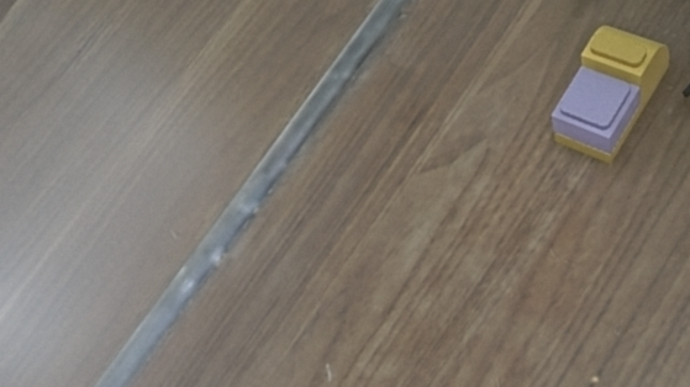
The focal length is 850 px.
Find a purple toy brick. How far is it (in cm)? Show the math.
Position in the image: (581, 115)
Endpoints: (562, 95), (629, 122)
Span in the image = √((629 − 562)² + (122 − 95)²) = 72 px
Actual span ≈ 3.7 cm
Depth = focal length × actual span / span in the image = 850 × 3.7 / 72 = 43.7 cm
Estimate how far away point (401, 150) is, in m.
0.485
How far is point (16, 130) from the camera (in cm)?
58.6
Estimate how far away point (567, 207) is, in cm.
44.2
